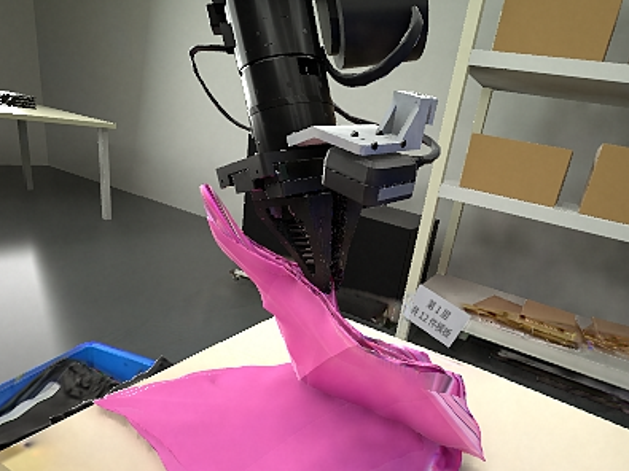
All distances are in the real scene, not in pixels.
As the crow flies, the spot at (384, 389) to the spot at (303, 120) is 23 cm.
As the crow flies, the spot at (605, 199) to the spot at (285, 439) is 172 cm.
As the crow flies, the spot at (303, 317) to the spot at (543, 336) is 172 cm.
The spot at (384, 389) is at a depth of 34 cm.
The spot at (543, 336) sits 163 cm from the camera.
